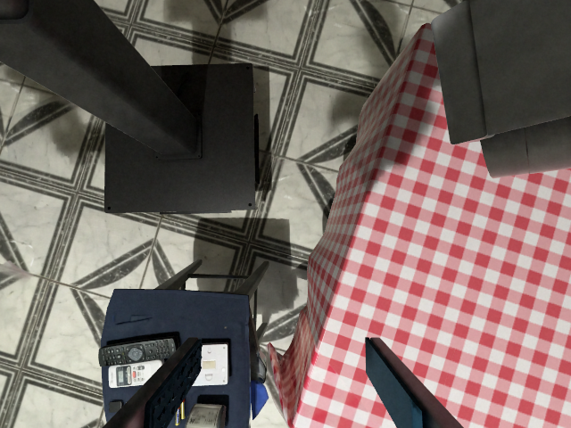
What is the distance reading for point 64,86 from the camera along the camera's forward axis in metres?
0.46

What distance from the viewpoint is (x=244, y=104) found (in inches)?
35.75

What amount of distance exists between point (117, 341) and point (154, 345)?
113 millimetres

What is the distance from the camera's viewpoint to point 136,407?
3.29 inches

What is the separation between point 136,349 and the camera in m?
0.56

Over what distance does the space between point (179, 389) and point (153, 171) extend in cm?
93.9

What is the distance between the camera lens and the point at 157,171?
89.8 centimetres

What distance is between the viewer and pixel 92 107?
0.54 metres

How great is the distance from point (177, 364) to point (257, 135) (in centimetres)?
103.7

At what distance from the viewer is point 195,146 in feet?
2.89

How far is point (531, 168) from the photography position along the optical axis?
0.07 metres

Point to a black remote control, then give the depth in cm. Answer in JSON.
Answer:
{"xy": [121, 349], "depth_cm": 56.1}

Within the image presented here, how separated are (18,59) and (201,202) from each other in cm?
56.1

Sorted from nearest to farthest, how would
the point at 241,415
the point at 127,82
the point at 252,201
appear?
the point at 127,82
the point at 241,415
the point at 252,201

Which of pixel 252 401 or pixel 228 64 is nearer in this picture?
pixel 252 401

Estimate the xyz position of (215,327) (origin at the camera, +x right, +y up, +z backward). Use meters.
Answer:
(-0.171, -0.278, -0.579)

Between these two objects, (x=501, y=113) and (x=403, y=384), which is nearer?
(x=501, y=113)

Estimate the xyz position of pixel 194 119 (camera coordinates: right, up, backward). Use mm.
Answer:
(-336, 346, -870)
